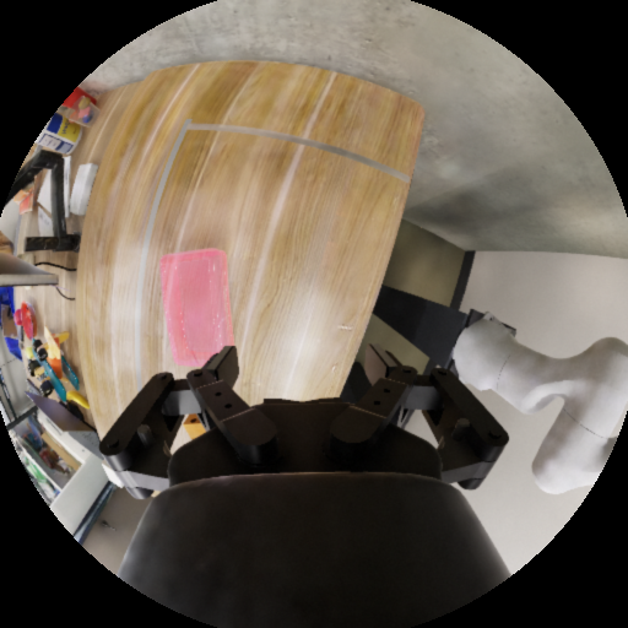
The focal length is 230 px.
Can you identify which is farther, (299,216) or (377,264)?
(377,264)

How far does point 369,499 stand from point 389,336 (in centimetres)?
142.8

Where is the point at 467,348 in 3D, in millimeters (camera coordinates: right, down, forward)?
(332, 75, 406)

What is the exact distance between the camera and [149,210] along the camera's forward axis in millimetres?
343

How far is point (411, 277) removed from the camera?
1.286 meters

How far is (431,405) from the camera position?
0.315 ft

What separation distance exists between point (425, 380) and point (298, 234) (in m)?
0.336

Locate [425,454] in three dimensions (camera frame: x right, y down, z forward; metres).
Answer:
(0.032, 0.041, 0.051)

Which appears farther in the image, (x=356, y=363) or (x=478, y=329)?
(x=356, y=363)

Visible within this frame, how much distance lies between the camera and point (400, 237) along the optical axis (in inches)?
48.33

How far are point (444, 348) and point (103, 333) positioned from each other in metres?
0.849

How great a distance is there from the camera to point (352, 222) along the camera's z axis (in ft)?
1.235

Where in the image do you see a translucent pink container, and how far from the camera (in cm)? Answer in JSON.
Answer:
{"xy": [205, 303], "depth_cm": 33.8}

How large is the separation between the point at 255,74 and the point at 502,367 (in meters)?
0.782

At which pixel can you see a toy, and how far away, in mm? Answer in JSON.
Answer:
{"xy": [68, 372], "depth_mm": 432}

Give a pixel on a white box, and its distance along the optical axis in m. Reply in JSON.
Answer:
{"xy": [81, 211], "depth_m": 0.331}

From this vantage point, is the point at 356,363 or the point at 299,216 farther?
the point at 356,363

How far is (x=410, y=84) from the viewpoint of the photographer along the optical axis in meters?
0.265

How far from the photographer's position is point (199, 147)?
32.2 centimetres

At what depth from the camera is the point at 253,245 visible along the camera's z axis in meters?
0.377
